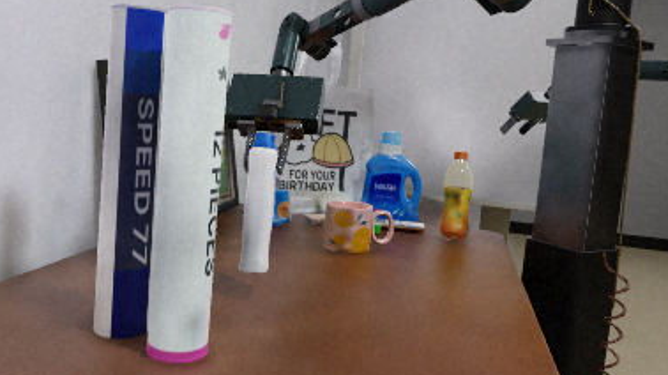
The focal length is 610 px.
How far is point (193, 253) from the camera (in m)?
0.671
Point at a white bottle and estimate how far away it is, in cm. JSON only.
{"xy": [264, 176], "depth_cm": 89.3}
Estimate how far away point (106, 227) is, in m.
0.731
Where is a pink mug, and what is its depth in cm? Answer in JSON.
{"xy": [352, 221], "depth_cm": 123.8}
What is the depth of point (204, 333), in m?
0.699
